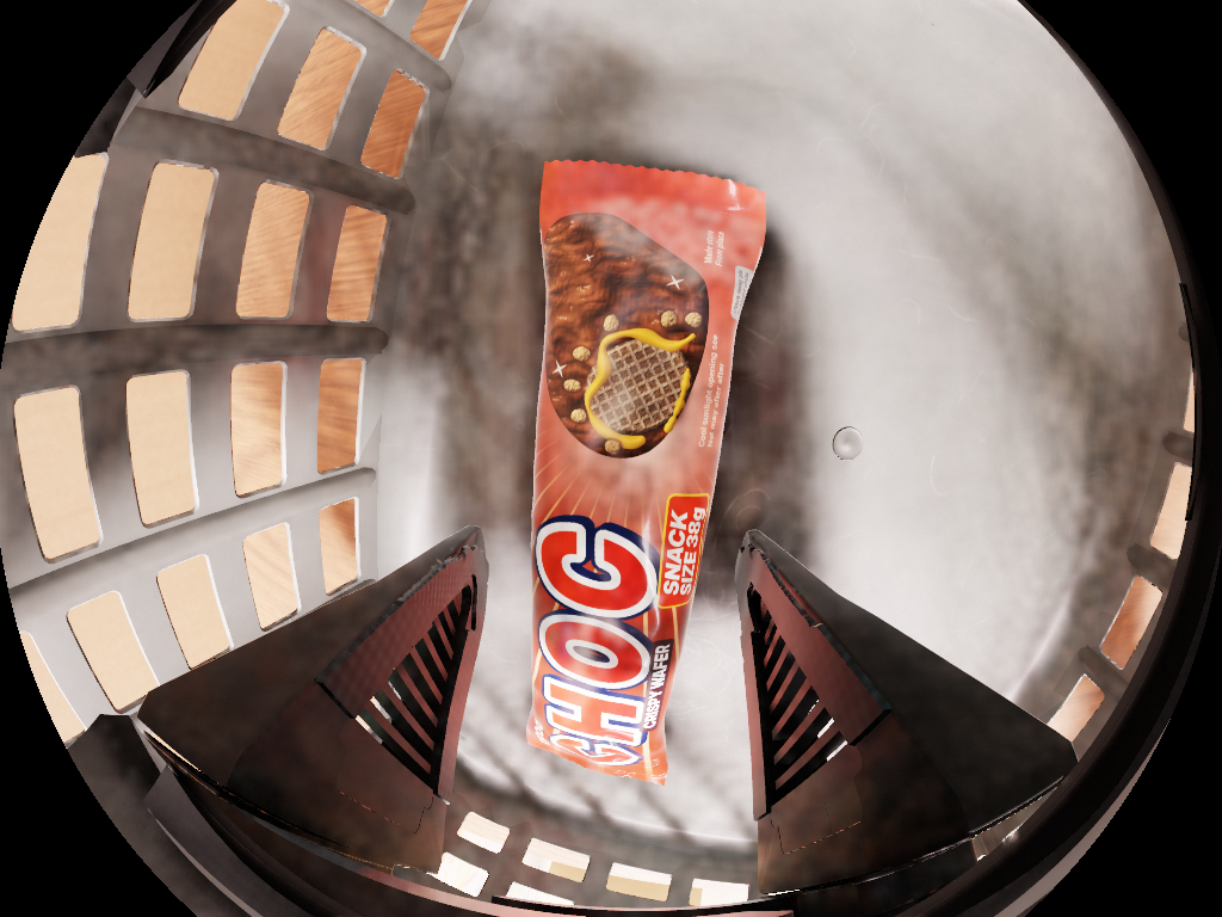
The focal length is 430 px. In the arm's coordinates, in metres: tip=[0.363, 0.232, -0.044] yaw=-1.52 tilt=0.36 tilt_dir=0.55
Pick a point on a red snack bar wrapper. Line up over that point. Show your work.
Red snack bar wrapper: pixel (627, 228)
Spot straight below the gripper: (622, 545)
Offset right in the image ~ 0.001 m
Offset up in the image ~ 0.073 m
Image right, in the arm's axes = (cos(yaw), sin(yaw)) = (cos(-1.52), sin(-1.52)) = (0.051, -0.999)
Image up, in the arm's axes = (-sin(yaw), cos(yaw)) = (0.999, 0.051)
Move = offset right * image right + offset up * image up = 0.001 * (0.051, -0.999) + 0.073 * (0.999, 0.051) = (0.073, 0.003) m
New position = tip + move = (0.363, 0.232) + (0.073, 0.003) = (0.436, 0.235) m
Length of the move = sqrt(0.073**2 + 0.003**2) = 0.073 m
Lined up before the move (within 0.02 m)? 0.073 >= 0.02, so no
